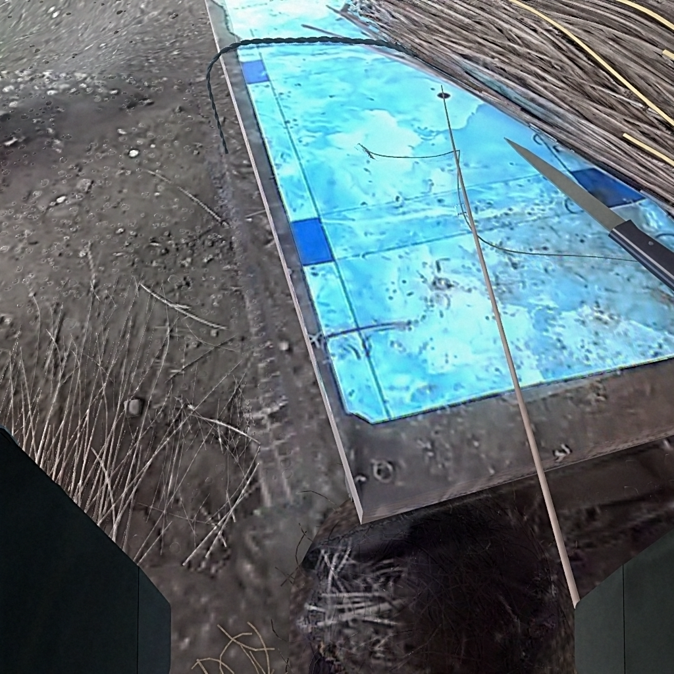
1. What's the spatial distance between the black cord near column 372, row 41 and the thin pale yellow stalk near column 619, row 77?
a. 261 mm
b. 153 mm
a
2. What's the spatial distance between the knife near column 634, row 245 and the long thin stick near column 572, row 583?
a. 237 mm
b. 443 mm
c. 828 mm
a
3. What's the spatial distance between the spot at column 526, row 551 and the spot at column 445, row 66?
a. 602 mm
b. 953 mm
a
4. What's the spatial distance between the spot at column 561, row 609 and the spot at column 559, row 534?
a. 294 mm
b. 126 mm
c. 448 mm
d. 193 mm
c
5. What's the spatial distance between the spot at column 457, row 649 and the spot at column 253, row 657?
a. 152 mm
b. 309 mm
b
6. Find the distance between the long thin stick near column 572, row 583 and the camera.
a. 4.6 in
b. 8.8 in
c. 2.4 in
b
